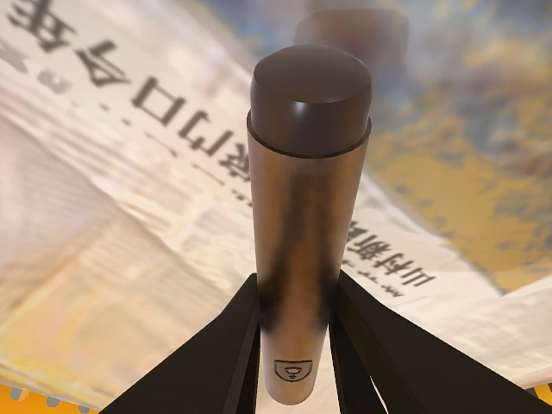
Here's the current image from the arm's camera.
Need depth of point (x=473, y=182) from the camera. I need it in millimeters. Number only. 104
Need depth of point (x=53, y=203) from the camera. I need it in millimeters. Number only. 110
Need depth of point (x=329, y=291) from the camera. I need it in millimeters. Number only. 96
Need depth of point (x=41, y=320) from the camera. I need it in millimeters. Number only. 129
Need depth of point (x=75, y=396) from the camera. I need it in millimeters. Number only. 141
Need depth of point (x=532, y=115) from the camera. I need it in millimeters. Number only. 89
